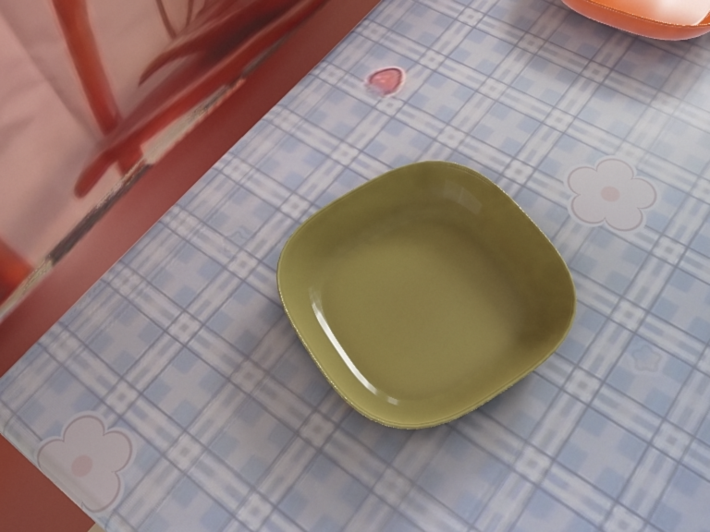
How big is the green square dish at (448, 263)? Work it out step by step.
Physical size ≈ 14.6 cm
Opposite edges: (316, 363), (532, 219)
Apparent size = sqrt((532 - 316)^2 + (363 - 219)^2) = 260 px
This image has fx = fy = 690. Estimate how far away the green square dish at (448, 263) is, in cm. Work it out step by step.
Distance = focal length * physical size / apparent size = 690 * 14.6 / 260 = 38.7 cm
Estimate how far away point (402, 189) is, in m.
0.420
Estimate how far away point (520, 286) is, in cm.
39.7
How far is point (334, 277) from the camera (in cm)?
40.9
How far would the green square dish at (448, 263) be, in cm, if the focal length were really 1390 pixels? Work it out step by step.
Distance = focal length * physical size / apparent size = 1390 * 14.6 / 260 = 78.1 cm
